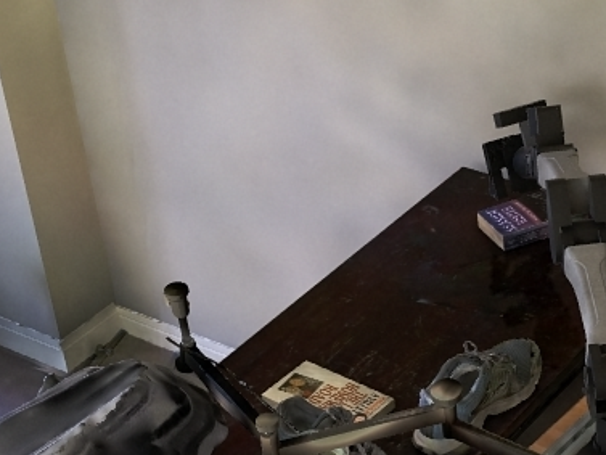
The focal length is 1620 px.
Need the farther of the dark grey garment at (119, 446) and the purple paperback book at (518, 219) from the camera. The purple paperback book.
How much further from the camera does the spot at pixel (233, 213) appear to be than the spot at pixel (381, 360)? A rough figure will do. 103 centimetres.
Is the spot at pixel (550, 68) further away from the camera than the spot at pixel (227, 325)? No.
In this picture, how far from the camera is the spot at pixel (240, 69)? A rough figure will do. 335 centimetres.
